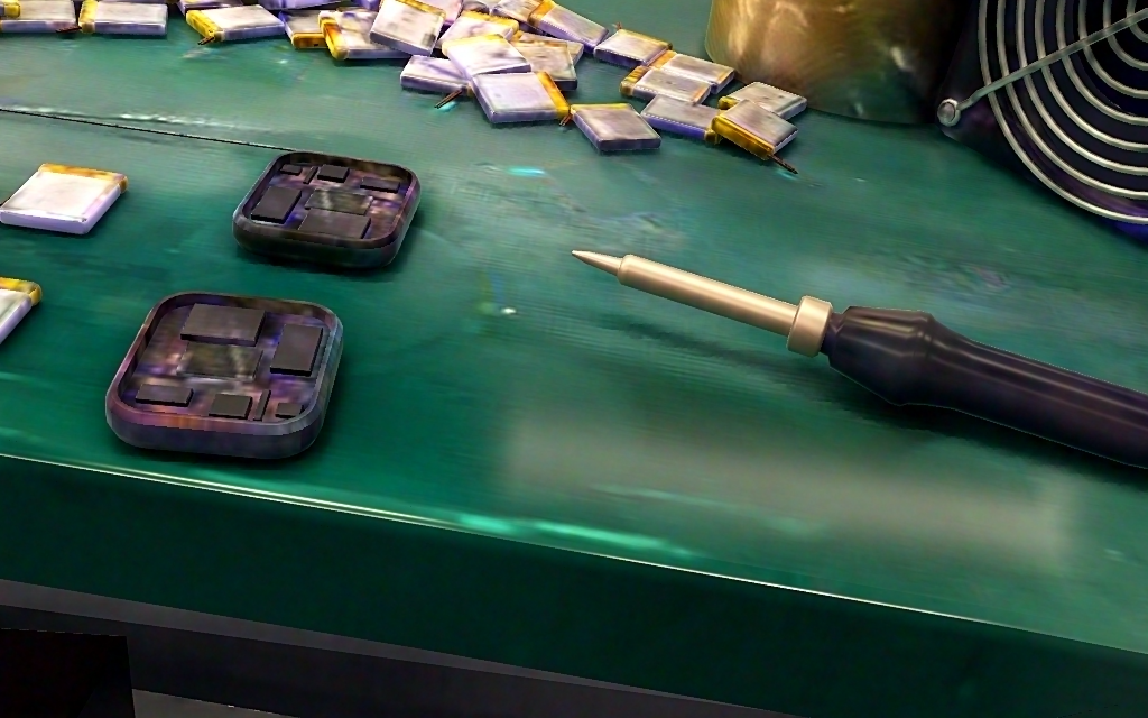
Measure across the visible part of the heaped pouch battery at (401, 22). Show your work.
Real size ≈ 1.9 cm
Edge pixels: (378, 15), (438, 35)
Size in the image = √((438 − 378)² + (35 − 15)²) = 63 px
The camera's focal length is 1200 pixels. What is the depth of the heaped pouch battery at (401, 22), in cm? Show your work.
Distance = focal length × real size / size in the image = 1200 × 1.9 / 63 = 36.2 cm
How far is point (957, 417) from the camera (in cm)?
25.0
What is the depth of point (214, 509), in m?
0.206
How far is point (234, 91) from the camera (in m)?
0.342
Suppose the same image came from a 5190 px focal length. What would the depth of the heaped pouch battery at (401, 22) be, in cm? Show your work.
Distance = focal length × real size / size in the image = 5190 × 1.9 / 63 = 156.5 cm
